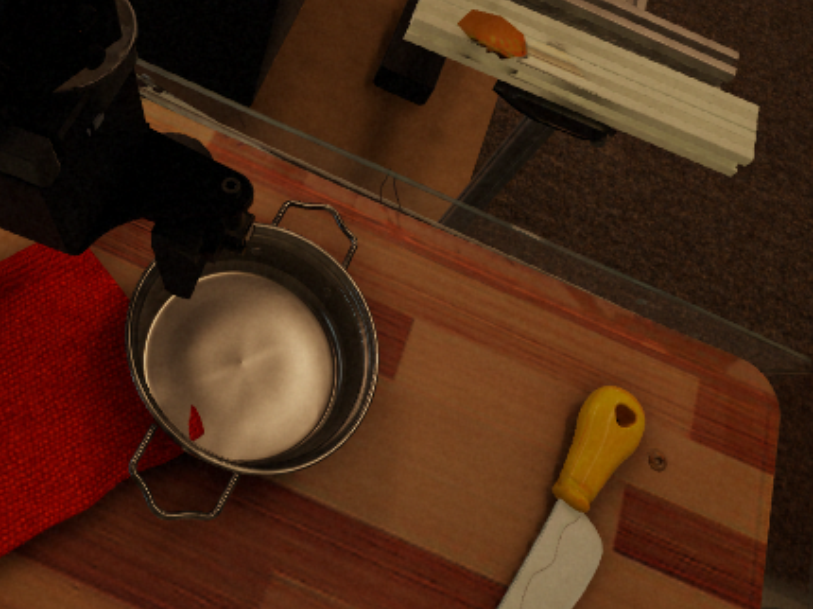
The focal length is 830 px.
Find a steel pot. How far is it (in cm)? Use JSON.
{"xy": [294, 371], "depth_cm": 33.8}
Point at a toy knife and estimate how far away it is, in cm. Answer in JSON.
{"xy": [558, 564], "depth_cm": 32.4}
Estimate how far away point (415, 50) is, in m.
0.836
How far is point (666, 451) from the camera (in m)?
0.358
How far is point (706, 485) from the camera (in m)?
0.355
